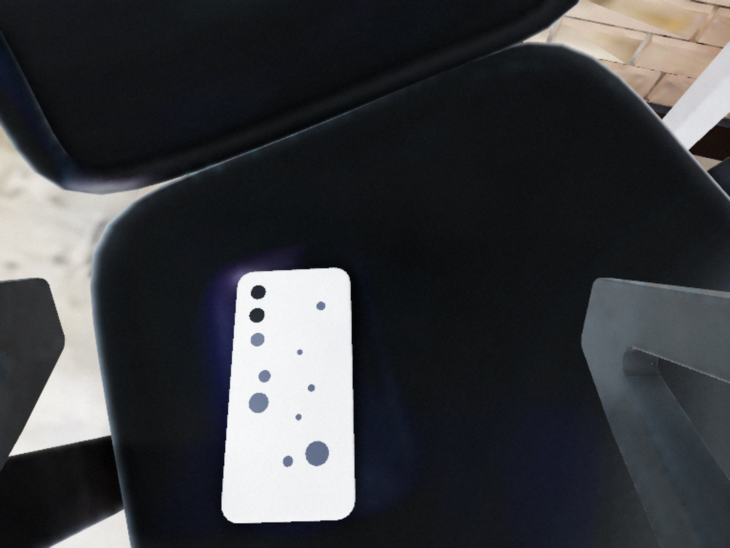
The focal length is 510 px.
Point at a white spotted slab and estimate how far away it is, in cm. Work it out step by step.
Location: (309, 431)
Endpoints: (283, 270), (288, 521)
Apparent size = sqrt((288 - 283)**2 + (521 - 270)**2) = 251 px
Real size ~ 16.1 cm
Depth = focal length * real size / apparent size = 510 * 16.1 / 251 = 32.7 cm
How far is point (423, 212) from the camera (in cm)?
38.8
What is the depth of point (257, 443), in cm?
31.5
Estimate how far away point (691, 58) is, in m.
0.710
